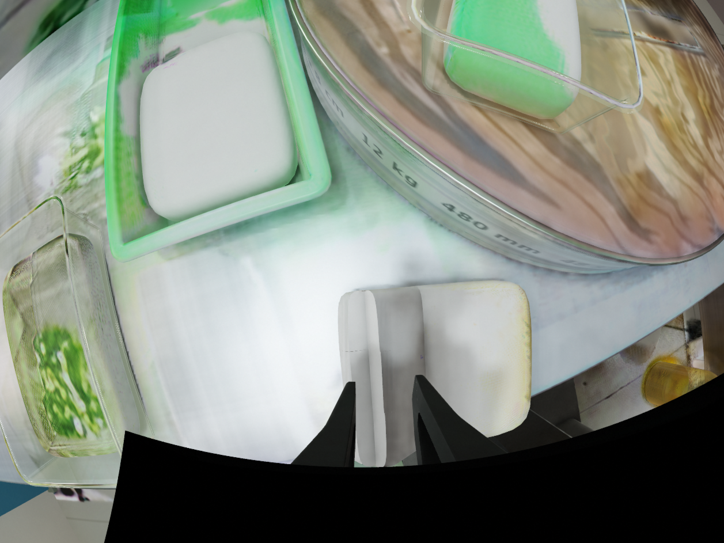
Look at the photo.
> I'd like the distance from the camera to the clear plastic tub seen at (453, 69). Answer in metres. Answer in a sentence.
From the lens, the clear plastic tub seen at (453, 69) is about 0.138 m away.
> Looking at this photo, what's the depth of the surface at (186, 429) in metres? Answer in a sentence.
The z-distance from the camera to the surface at (186, 429) is 0.238 m.
> How far does the camera sit from the surface at (670, 257) in metres? Answer in a sentence.
The surface at (670, 257) appears at a camera distance of 0.162 m.
> Which is the far one, the surface at (349, 385) or the surface at (439, 540)? Answer in a sentence.
Of the surface at (349, 385) and the surface at (439, 540), the camera is farther from the surface at (349, 385).
> is the surface at (284, 237) behind the surface at (639, 76) depth-wise
yes
